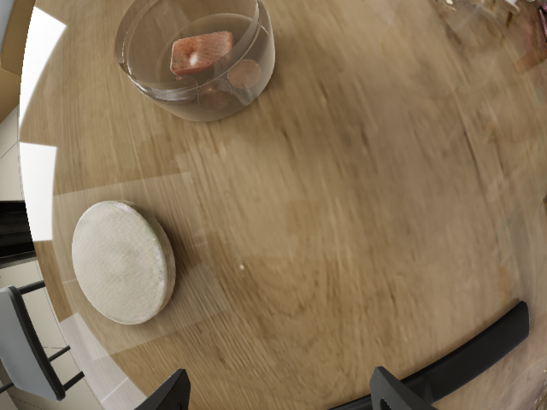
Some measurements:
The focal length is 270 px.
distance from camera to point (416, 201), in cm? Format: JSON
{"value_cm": 15.1}
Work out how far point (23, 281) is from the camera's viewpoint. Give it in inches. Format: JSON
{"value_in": 42.1}
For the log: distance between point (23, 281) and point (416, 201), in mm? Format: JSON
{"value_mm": 1915}
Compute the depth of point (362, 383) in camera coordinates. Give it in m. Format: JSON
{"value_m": 0.156}
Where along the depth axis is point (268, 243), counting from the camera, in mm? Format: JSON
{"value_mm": 160}
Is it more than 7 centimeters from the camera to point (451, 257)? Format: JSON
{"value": true}
